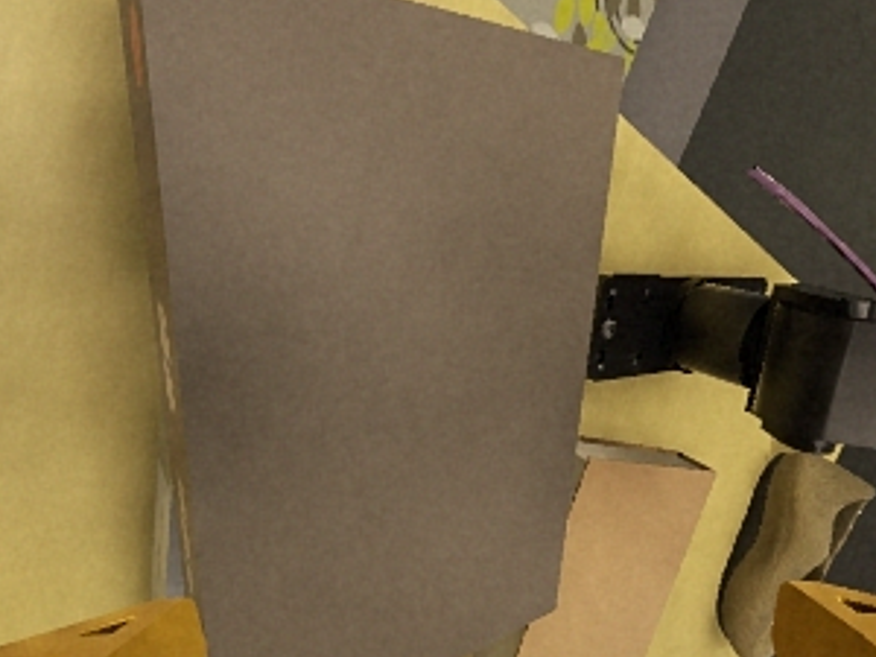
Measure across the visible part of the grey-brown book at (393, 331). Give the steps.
Actual size ≈ 16.5 cm
Edge pixels: (157, 358), (592, 310)
Apparent size = √((592 - 157)² + (358 - 310)²) = 438 px
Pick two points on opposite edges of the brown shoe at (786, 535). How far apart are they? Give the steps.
Actual size ≈ 21.5 cm
Edge pixels: (727, 638), (830, 461)
Apparent size = √((830 - 727)² + (638 - 461)²) = 205 px
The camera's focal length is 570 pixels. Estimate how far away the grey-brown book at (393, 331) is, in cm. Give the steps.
Distance from the camera = focal length × actual size / apparent size = 570 × 16.5 / 438 = 21.5 cm
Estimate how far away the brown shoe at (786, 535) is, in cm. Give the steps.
Distance from the camera = focal length × actual size / apparent size = 570 × 21.5 / 205 = 59.8 cm
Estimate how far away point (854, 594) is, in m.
0.085
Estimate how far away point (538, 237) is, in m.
0.223
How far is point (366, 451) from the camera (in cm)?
20.3
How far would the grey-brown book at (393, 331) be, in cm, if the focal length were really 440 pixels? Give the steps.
Distance from the camera = focal length × actual size / apparent size = 440 × 16.5 / 438 = 16.6 cm
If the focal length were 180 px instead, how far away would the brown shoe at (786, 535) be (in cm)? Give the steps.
Distance from the camera = focal length × actual size / apparent size = 180 × 21.5 / 205 = 18.9 cm
